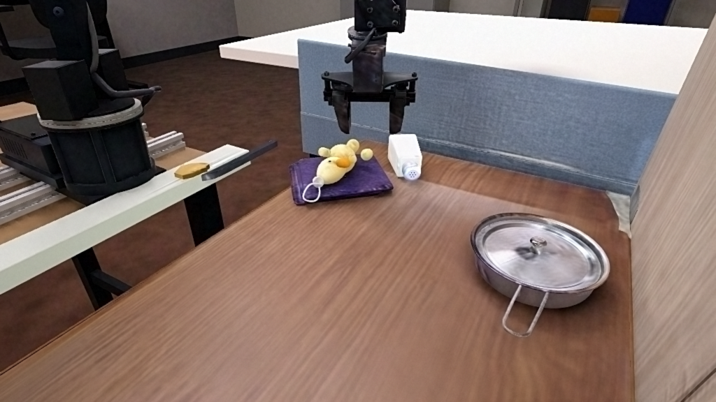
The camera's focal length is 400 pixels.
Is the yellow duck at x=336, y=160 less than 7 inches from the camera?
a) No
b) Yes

a

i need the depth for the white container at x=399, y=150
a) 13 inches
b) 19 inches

b

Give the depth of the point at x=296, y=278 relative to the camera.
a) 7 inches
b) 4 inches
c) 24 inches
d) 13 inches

d

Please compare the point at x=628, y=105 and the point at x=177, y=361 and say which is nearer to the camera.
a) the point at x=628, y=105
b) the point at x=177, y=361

b

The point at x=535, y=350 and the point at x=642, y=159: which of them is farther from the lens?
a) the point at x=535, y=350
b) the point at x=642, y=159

b

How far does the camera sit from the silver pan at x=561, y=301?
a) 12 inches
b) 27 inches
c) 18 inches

a

